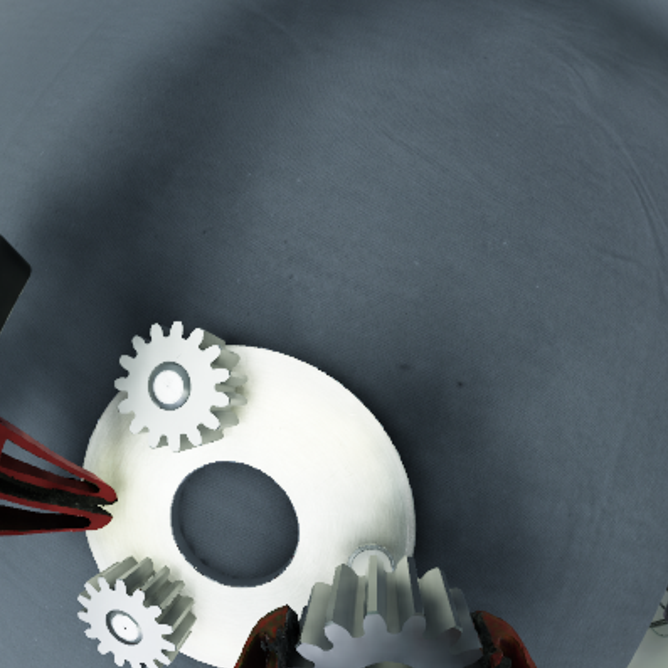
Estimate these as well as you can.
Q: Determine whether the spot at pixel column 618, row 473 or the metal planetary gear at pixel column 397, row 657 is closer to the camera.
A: Between the spot at pixel column 618, row 473 and the metal planetary gear at pixel column 397, row 657, the one closer to the camera is the metal planetary gear at pixel column 397, row 657.
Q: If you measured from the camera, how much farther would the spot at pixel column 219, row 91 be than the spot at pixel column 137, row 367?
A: Behind the spot at pixel column 137, row 367, at a greater camera distance, sits the spot at pixel column 219, row 91, by 5.6 centimetres.
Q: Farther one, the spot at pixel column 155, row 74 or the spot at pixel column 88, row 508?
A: Of the spot at pixel column 155, row 74 and the spot at pixel column 88, row 508, the more distant from the viewpoint is the spot at pixel column 155, row 74.
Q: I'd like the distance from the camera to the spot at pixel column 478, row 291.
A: From where the picture was taken, the spot at pixel column 478, row 291 is about 16.2 centimetres away.
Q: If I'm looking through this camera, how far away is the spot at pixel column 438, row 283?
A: The camera's distance to the spot at pixel column 438, row 283 comes out to 16.3 centimetres.
